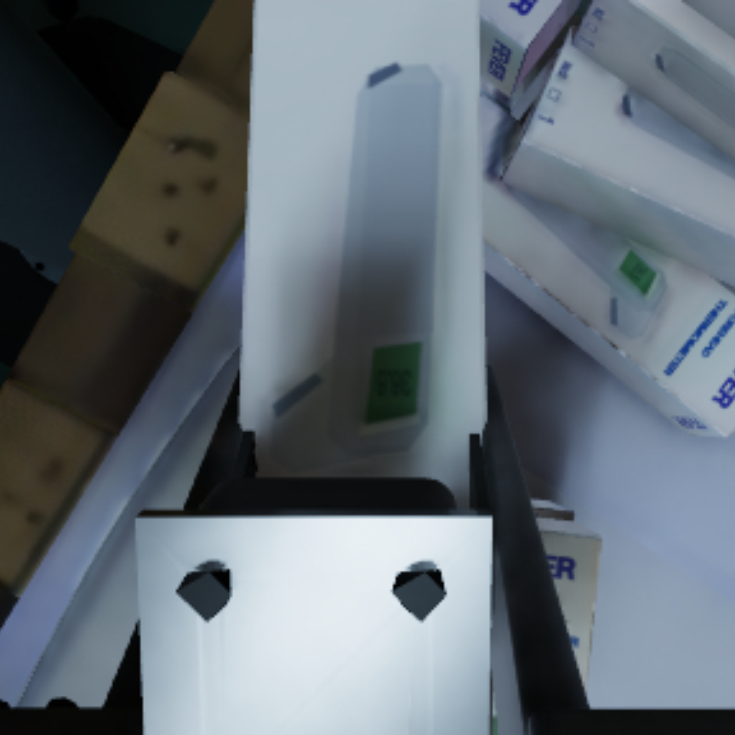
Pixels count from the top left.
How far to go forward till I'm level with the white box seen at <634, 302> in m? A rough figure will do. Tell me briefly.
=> 0.14 m forward.
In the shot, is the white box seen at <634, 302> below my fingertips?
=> No.
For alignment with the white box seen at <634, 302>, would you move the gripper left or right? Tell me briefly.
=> Right, that's it.
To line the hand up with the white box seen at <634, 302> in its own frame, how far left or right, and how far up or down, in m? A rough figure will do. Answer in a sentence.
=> Move the gripper 0.10 m right and 0.05 m down.
